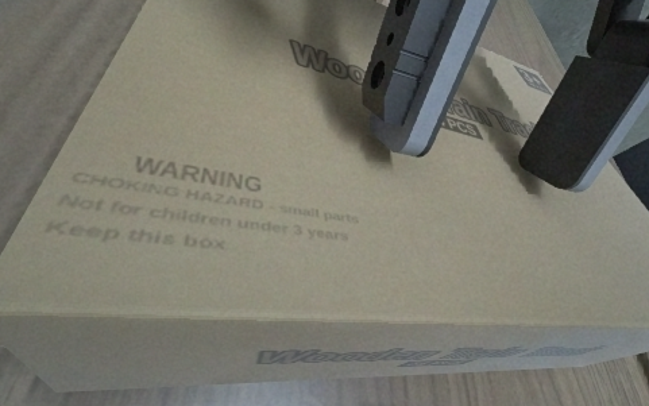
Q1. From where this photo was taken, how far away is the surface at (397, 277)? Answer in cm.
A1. 6.7

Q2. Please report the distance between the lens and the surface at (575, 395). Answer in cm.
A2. 17.0

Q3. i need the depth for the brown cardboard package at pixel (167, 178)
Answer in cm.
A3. 6.0

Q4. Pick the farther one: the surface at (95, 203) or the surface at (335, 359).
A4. surface at (335, 359)

